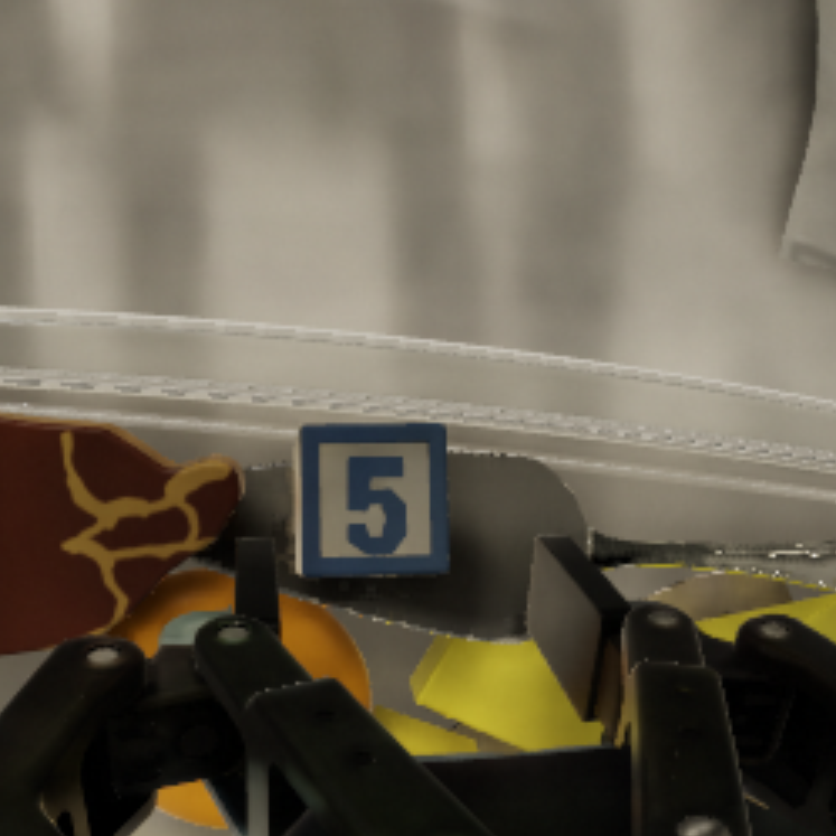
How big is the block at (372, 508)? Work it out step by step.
Actual size ~ 3.0 cm
Endpoints: (372, 423), (372, 577)
Size in the image = 577 - 423 = 154 px
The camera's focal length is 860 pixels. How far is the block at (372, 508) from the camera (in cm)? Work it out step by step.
Distance from the camera = focal length * actual size / size in the image = 860 * 3.0 / 154 = 16.8 cm
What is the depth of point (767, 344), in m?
0.203
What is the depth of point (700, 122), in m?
0.187
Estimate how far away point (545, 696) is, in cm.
20.4
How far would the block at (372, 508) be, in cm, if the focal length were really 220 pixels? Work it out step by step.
Distance from the camera = focal length * actual size / size in the image = 220 * 3.0 / 154 = 4.3 cm
